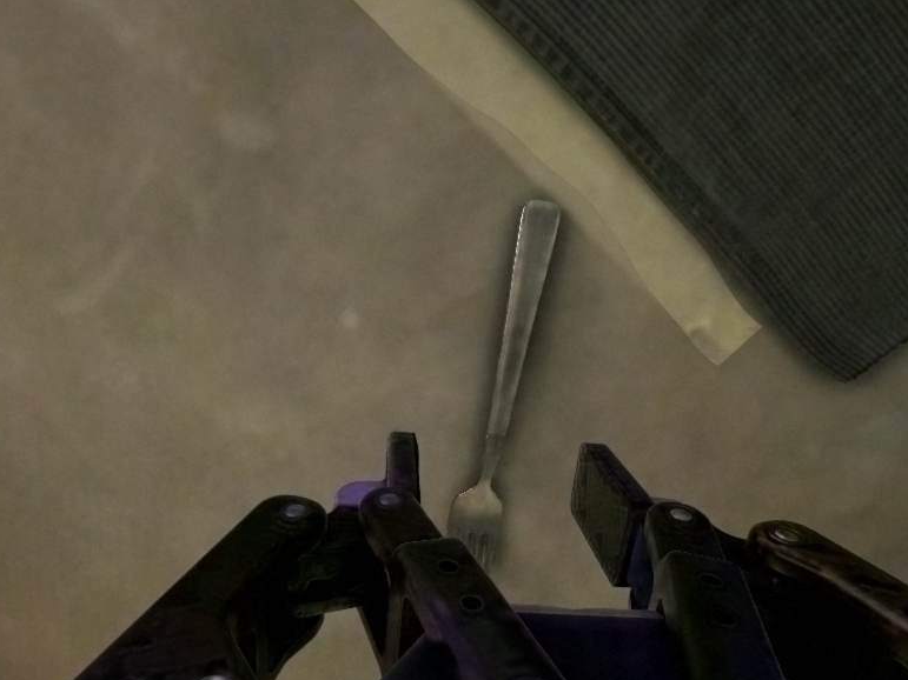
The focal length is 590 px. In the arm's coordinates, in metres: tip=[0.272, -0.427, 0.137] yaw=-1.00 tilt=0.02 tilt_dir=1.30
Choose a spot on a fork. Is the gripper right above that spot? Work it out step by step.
Fork: pixel (472, 507)
Going straight down, the gripper lands at: (458, 368)
Offset right in the image ≈ 0.014 m
Offset up in the image ≈ -0.069 m
Image right, in the arm's axes = (cos(yaw), sin(yaw)) = (cos(-1.00), sin(-1.00)) = (0.540, -0.841)
Image up, in the arm's axes = (-sin(yaw), cos(yaw)) = (0.841, 0.540)
Move = offset right × image right + offset up × image up = 0.014 × (0.540, -0.841) + (-0.069) × (0.841, 0.540) = (-0.050, -0.049) m
New position = tip + move = (0.272, -0.427) + (-0.050, -0.049) = (0.222, -0.476) m
Distance to move = √((-0.050)² + (-0.049)²) = 0.070 m
Lined up (within 0.02 m)? 0.070 ≥ 0.02, so no
